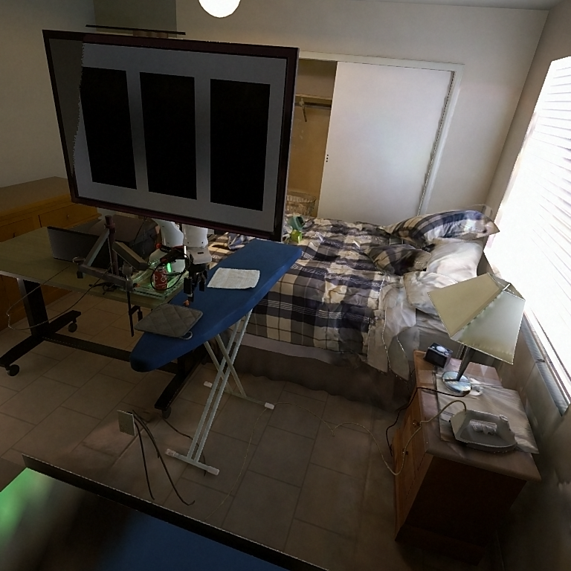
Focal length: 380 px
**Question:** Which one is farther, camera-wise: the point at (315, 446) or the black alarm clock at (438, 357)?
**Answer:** the point at (315, 446)

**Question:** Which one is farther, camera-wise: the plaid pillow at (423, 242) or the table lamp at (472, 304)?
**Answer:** the plaid pillow

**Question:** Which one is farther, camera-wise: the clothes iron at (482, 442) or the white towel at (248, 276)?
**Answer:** the white towel

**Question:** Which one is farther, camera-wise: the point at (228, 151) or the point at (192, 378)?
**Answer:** the point at (192, 378)

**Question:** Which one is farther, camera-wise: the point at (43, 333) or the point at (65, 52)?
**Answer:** the point at (43, 333)

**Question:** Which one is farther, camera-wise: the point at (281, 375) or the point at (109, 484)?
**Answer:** the point at (281, 375)

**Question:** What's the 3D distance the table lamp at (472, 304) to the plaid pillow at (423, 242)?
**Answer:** 1.5 m

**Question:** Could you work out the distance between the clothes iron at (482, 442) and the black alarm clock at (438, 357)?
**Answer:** 0.5 m

